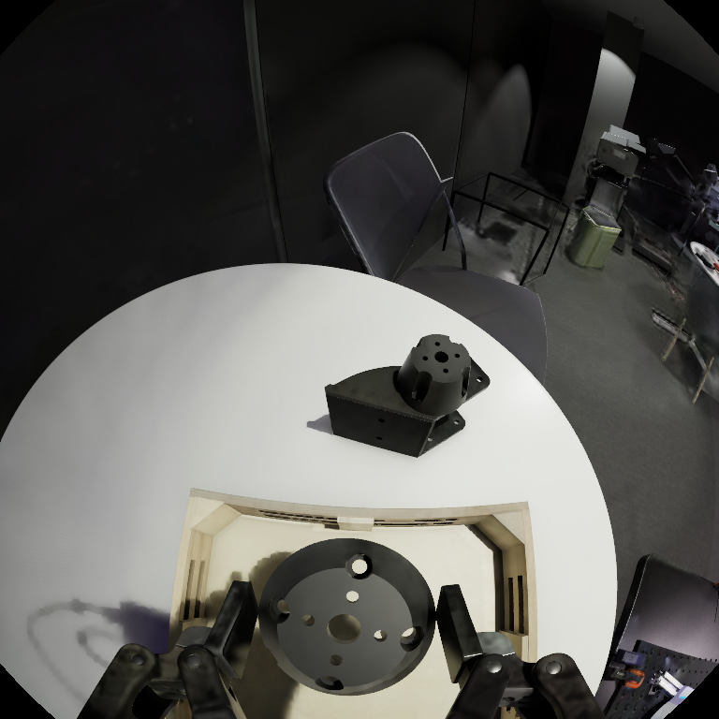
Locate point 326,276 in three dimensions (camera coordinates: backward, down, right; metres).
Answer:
(-0.503, -0.132, -0.053)

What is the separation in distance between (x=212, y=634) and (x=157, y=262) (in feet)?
3.112

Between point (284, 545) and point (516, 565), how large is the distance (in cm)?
21.4

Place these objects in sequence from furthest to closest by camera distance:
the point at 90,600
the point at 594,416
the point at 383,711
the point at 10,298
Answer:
the point at 594,416, the point at 10,298, the point at 90,600, the point at 383,711

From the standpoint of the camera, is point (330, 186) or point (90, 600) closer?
point (90, 600)

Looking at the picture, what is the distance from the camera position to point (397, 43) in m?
0.913

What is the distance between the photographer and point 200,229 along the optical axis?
0.826 metres

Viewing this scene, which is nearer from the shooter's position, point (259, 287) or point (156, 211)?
point (259, 287)

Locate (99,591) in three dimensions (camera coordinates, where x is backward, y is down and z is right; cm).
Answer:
(-20.8, 25.4, -28.5)

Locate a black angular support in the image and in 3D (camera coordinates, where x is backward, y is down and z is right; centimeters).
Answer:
[366,396], at (-26.6, 3.0, 0.6)

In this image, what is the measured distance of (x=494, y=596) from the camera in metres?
0.229

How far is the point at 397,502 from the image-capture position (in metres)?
0.295

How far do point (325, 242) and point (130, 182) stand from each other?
85.7cm

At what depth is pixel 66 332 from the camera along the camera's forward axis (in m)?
0.627

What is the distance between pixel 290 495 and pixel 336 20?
51.97 inches

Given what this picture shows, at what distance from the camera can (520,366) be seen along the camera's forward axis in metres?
0.394

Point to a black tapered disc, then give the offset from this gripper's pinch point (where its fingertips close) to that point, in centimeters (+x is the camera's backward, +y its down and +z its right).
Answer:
[405,593], offset (1.8, -1.1, 2.2)

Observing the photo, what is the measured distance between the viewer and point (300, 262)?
1259 mm

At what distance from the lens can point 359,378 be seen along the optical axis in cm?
27.7
